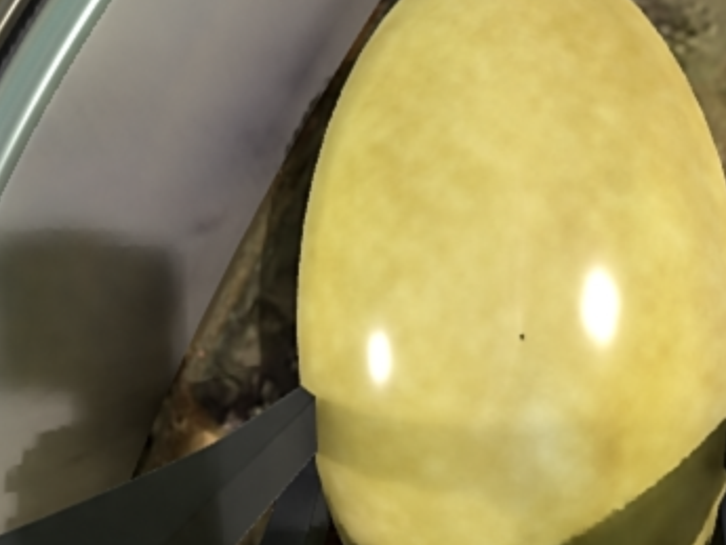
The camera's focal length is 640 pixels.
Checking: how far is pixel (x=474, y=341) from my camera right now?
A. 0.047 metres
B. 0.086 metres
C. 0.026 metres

B

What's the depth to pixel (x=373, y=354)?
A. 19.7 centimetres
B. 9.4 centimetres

B

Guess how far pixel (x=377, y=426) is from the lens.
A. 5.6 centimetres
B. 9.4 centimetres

B

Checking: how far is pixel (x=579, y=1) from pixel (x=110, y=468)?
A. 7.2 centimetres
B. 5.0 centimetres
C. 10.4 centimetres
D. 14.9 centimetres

D

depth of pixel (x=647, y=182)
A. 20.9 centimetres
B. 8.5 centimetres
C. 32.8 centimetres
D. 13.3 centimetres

B

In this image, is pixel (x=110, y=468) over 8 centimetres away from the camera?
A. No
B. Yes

B

